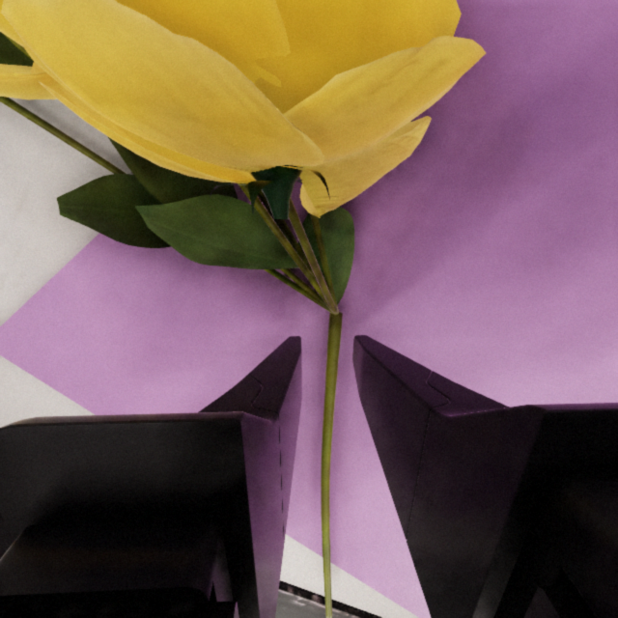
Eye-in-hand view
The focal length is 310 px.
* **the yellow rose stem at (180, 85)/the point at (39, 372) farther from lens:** the point at (39, 372)
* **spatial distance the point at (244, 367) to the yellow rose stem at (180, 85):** 4.2 in
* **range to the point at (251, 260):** 3.5 in
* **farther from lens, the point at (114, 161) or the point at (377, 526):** the point at (377, 526)
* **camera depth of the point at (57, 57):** 1.3 in
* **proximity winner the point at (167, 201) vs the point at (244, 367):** the point at (167, 201)
